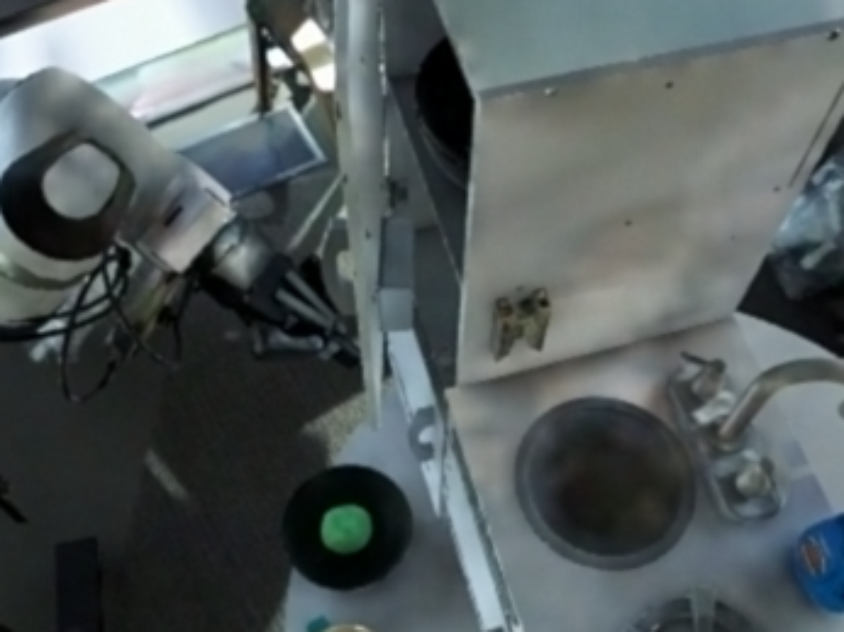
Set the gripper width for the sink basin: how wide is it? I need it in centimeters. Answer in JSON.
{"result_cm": 16.3}
